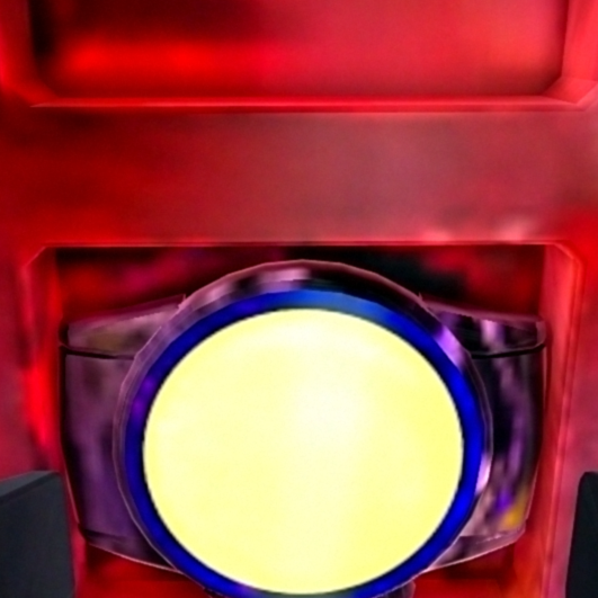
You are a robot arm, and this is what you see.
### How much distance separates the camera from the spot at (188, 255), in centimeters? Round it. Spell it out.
Nine centimetres.

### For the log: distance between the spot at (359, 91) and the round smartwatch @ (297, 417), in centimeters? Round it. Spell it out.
Four centimetres.

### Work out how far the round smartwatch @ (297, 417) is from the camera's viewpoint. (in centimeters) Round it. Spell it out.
Nine centimetres.

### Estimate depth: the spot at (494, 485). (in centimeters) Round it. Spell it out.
Nine centimetres.

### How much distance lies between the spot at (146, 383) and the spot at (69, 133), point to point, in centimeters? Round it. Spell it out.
Three centimetres.

